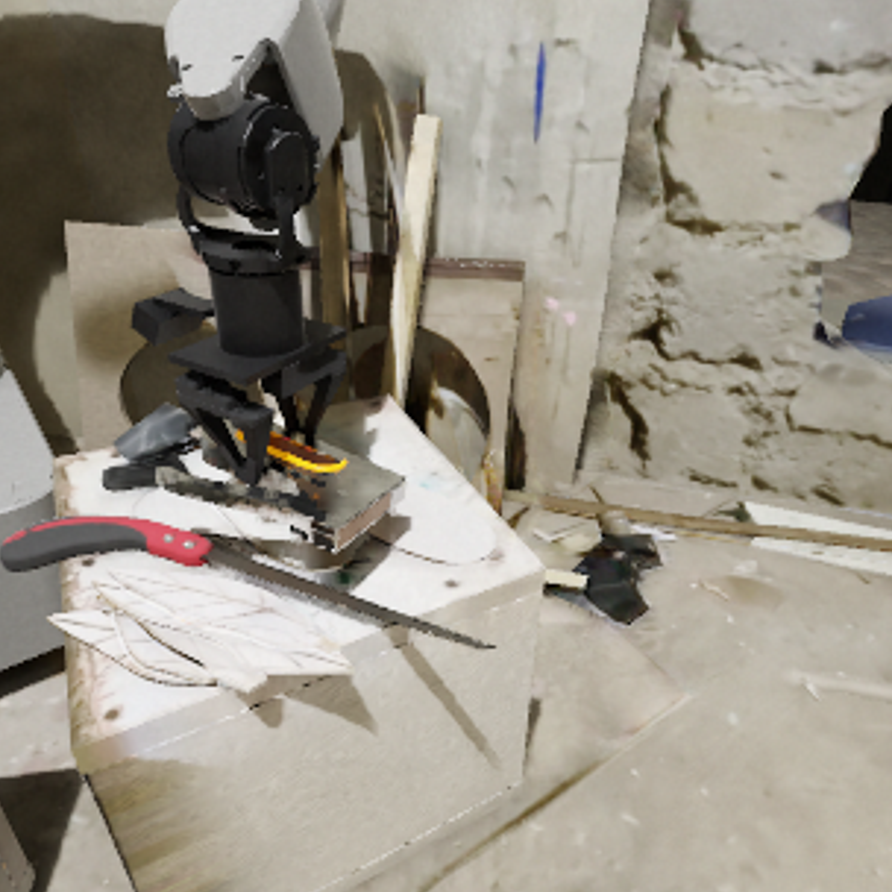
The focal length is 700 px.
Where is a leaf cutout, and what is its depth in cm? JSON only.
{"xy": [245, 646], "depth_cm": 44.0}
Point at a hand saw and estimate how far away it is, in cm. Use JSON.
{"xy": [80, 532], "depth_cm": 51.0}
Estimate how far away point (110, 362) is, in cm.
99.0
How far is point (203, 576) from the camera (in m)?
0.49
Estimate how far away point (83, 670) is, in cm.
43.1
